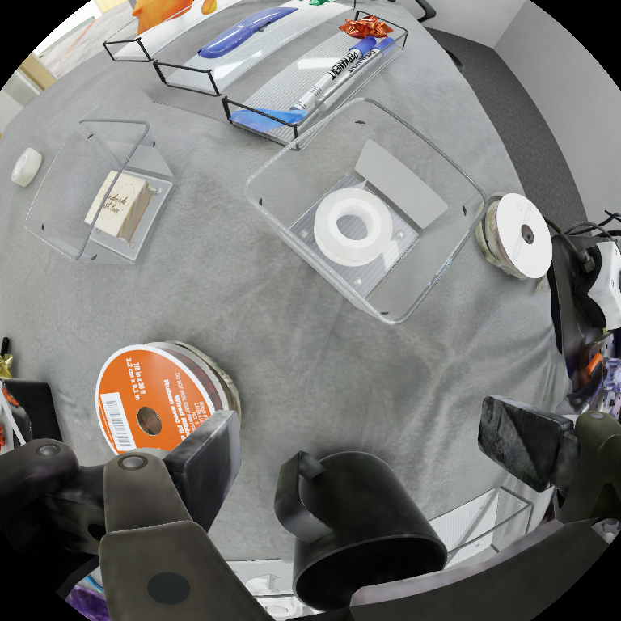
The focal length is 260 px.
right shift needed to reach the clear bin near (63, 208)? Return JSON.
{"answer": false}
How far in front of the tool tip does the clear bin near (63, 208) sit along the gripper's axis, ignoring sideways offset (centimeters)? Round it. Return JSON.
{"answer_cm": 5}
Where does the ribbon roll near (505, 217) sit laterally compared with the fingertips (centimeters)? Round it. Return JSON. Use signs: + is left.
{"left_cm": -15}
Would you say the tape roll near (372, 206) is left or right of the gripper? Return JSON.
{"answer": "right"}
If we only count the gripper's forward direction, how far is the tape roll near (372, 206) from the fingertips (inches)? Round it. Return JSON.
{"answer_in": 3}
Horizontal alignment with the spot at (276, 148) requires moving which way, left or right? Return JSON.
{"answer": "left"}
